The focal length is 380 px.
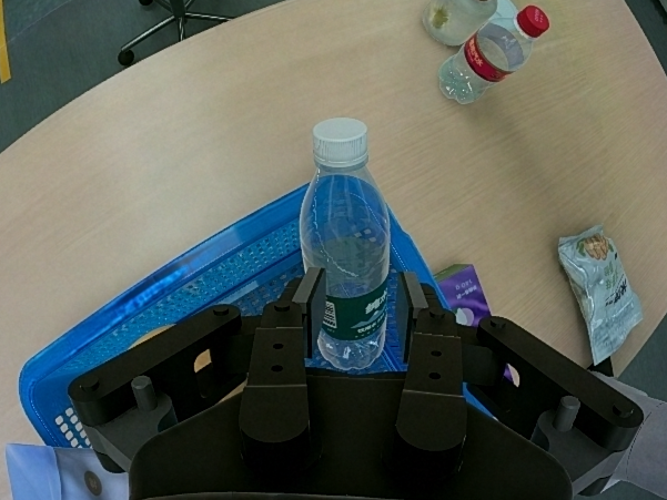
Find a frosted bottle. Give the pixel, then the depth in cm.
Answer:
[445,7], 35.5 cm

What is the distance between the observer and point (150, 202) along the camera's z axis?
347 mm

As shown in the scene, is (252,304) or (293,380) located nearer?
(293,380)

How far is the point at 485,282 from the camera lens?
414 mm

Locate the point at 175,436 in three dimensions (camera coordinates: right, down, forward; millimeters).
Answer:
(-31, 36, 62)

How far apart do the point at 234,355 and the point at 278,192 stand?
0.278 meters

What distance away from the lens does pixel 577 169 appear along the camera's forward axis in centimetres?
45.2

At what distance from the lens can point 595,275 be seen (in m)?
0.408

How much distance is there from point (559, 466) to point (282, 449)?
50mm

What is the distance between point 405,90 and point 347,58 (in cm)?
7.7

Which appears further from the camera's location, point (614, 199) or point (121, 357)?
point (614, 199)

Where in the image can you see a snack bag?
(614, 304)

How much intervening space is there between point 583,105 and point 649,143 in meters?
0.201

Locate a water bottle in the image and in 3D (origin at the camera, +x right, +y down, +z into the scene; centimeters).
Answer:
(334, 214), at (0.1, -2.1, 22.0)

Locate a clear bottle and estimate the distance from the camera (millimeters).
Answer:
(462, 75), 358 millimeters

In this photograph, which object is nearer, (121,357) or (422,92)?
(121,357)

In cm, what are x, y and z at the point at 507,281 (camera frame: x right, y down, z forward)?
(21.0, 3.9, 42.1)

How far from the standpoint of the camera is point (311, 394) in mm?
78

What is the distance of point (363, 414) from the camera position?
0.071 meters

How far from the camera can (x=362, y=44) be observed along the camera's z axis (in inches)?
15.52

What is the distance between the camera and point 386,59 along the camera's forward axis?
39.9 centimetres
